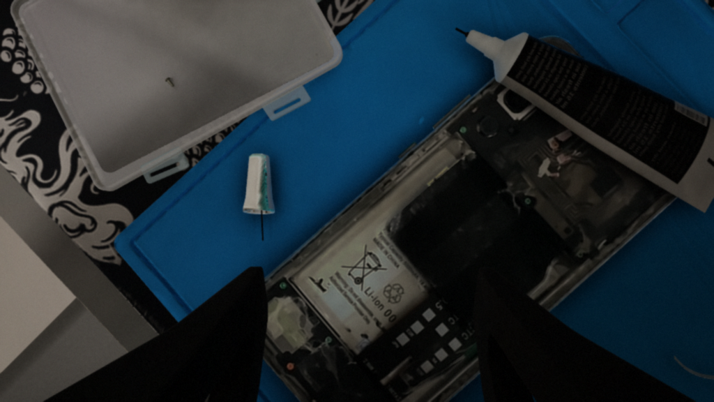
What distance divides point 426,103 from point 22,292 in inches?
41.87

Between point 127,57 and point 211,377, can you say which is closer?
point 211,377

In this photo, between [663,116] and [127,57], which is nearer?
[663,116]

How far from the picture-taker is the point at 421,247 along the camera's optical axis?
189 millimetres

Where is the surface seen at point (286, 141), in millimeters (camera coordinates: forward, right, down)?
(206, -27, -23)

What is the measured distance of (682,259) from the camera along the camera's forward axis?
0.648 ft

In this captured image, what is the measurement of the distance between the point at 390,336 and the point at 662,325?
10.3 centimetres

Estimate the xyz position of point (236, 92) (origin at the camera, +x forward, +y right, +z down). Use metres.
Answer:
(0.203, -0.047, -0.042)

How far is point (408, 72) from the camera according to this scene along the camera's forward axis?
0.673ft

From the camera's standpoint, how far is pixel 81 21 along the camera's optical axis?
209mm

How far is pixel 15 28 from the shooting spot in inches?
8.45

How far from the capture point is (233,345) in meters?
0.09

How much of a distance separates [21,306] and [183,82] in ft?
3.33

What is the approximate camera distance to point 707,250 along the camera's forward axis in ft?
0.65

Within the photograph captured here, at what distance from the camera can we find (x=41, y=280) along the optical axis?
3.295 feet

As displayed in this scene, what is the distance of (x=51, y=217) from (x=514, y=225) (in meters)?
0.18

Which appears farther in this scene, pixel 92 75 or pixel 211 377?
pixel 92 75
